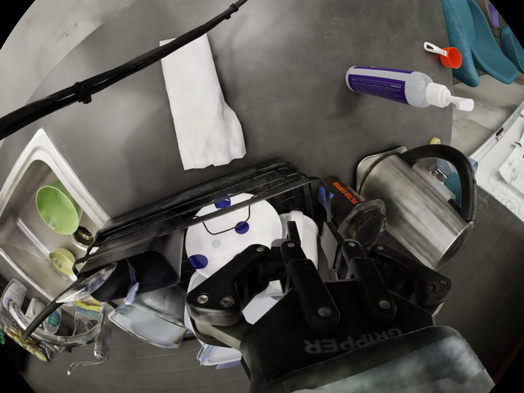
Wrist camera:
Lateral offset, tool tip to the white folded towel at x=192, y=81? I need it in cm. Tell me briefly.
=> Probably 13.4 centimetres to the left.
Figure out the distance from the fingertips to the black dish rack at x=283, y=195. I need it in cm. Tell me briefly.
=> approx 20.5 centimetres
In the wrist-mounted camera's picture, how far above or below the tool's aim does the silver electric kettle at x=423, y=231 appear? I need it in cm. Tell me briefly.
=> That's 5.3 centimetres down, gripper frame.
Please estimate how far the clear rectangular container at x=161, y=327 lies ahead of the gripper tips along its pointing axis. I need it in cm. Tell me briefly.
=> About 6.8 centimetres along the axis.
how far should the hand go to the side and up or down to be in front of the purple pump bottle at x=363, y=81
I need it in cm. Reply in plain English.
=> 10.7 centimetres to the right and 16.8 centimetres up to line up with the purple pump bottle at x=363, y=81.
In which direction and by how much should the end effector translate sideways to align with the silver electric kettle at x=423, y=231? I need it in cm. Tell me briefly.
=> Approximately 22.1 centimetres to the right.
